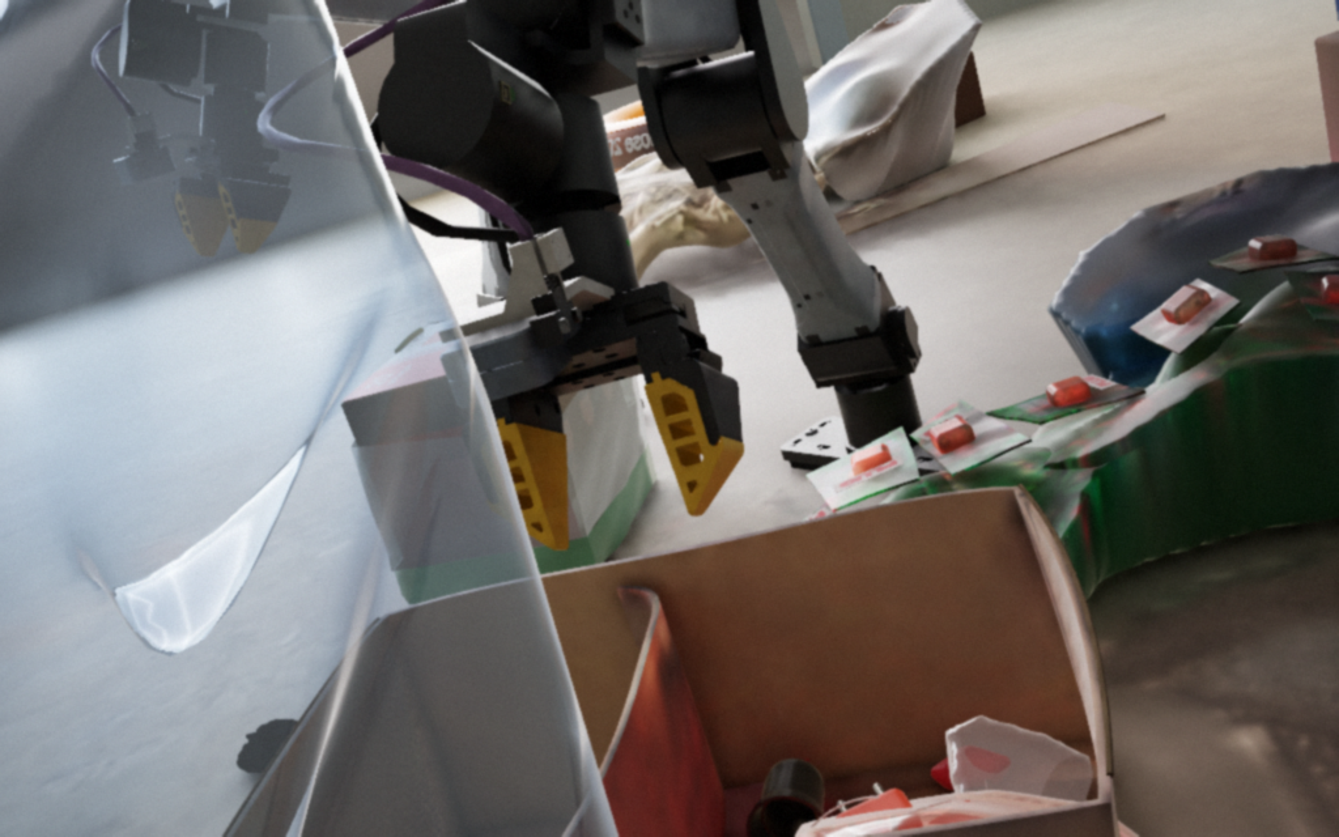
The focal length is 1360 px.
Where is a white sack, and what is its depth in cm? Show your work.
Pixel: (884, 118)
Edges: (816, 167), (972, 45)
Size in the image = √((972 - 816)² + (167 - 45)²) = 198 px
Physical size ≈ 26.0 cm
Depth = focal length · physical size / size in the image = 1360 · 26.0 / 198 = 178.6 cm
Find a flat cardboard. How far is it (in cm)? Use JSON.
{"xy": [1029, 154], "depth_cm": 200.1}
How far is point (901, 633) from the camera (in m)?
0.728
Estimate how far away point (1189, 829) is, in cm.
64.6
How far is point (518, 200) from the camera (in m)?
0.600
